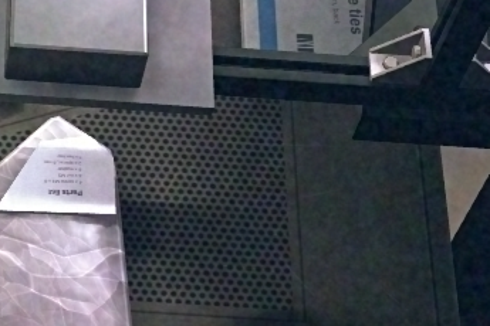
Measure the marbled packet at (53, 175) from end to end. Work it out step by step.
Physical size: about 6.0 cm
Edge pixels: (18, 173), (115, 179)
Size in pixels = sqrt((115 - 18)^2 + (179 - 173)^2) = 97 px
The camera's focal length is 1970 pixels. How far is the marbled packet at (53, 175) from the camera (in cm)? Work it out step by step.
Depth = focal length * physical size / size in pixels = 1970 * 6.0 / 97 = 121.9 cm
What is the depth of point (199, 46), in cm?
105.7
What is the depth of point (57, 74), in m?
1.03
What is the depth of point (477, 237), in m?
1.28
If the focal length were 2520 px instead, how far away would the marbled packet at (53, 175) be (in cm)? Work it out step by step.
Depth = focal length * physical size / size in pixels = 2520 * 6.0 / 97 = 155.9 cm
